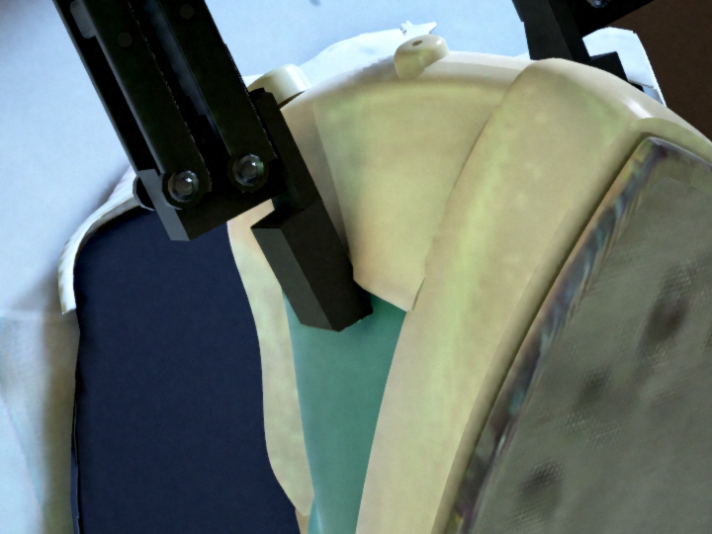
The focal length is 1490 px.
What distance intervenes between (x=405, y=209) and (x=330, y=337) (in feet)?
0.124

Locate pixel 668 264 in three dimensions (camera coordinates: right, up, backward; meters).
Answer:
(0.042, 0.000, -0.200)

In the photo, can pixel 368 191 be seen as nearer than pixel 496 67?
No

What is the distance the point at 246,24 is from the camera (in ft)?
1.825

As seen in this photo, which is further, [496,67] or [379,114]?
[379,114]

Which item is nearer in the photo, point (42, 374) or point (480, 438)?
point (480, 438)

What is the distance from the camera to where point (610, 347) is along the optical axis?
20.4cm

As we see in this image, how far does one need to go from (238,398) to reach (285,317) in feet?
0.449

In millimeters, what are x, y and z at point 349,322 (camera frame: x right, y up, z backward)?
(-1, -9, -228)

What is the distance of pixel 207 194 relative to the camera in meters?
0.223

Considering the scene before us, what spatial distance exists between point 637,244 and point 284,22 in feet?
1.246

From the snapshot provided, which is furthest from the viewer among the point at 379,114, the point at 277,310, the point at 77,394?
the point at 77,394

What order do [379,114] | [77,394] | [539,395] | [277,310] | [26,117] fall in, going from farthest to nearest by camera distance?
[26,117] → [77,394] → [277,310] → [379,114] → [539,395]

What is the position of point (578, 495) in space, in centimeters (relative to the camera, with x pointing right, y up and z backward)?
(3.4, -3.5, -22.8)

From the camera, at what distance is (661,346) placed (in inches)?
8.40

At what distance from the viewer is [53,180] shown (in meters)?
0.518

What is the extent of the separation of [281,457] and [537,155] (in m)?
0.203

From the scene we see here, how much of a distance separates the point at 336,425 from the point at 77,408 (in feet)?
0.742

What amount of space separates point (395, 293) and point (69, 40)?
0.370 meters

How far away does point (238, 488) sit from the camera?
0.437 metres

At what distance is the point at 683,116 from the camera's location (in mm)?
1532

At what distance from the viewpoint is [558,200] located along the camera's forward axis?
18.8 centimetres

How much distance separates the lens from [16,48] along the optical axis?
555mm
